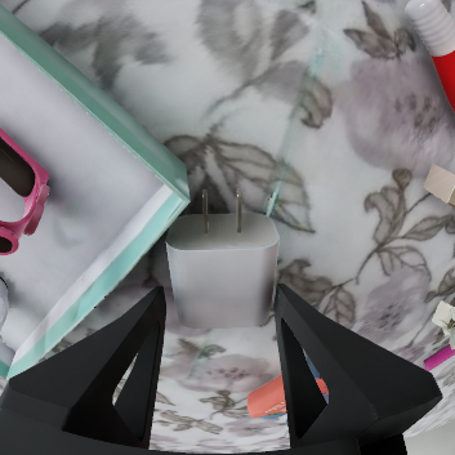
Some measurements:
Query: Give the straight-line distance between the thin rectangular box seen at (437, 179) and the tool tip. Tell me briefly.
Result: It measures 119 mm.
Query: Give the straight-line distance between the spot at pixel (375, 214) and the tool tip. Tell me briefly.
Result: It measures 86 mm.
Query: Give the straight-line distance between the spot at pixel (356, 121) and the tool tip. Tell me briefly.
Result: It measures 95 mm.
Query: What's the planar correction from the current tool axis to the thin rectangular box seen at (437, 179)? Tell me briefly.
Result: Move the gripper 106 mm right and 53 mm up.
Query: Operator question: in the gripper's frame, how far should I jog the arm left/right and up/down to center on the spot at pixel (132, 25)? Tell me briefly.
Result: Go 36 mm left and 109 mm up.
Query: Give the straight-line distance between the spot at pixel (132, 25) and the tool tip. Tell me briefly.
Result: It measures 117 mm.
